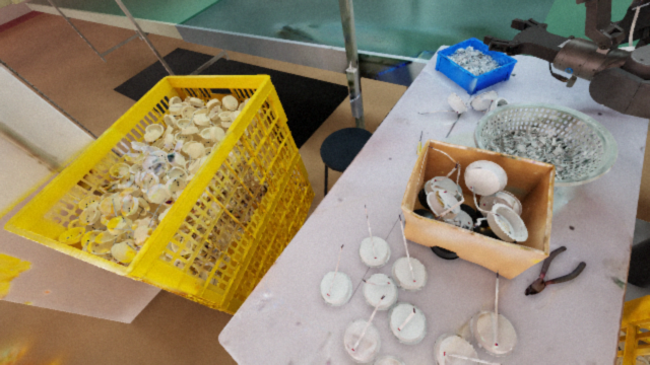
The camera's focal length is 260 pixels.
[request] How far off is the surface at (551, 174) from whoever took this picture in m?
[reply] ~0.452 m
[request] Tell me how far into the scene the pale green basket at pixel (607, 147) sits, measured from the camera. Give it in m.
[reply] ~0.528 m
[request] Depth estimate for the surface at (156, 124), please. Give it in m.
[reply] ~1.190 m
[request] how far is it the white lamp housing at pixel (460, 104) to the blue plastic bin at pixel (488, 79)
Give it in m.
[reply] ~0.164 m
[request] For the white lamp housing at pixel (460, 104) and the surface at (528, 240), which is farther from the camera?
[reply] the white lamp housing at pixel (460, 104)
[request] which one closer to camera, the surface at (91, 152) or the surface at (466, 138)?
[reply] the surface at (466, 138)
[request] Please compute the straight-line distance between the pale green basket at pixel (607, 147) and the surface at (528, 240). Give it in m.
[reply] ~0.289 m
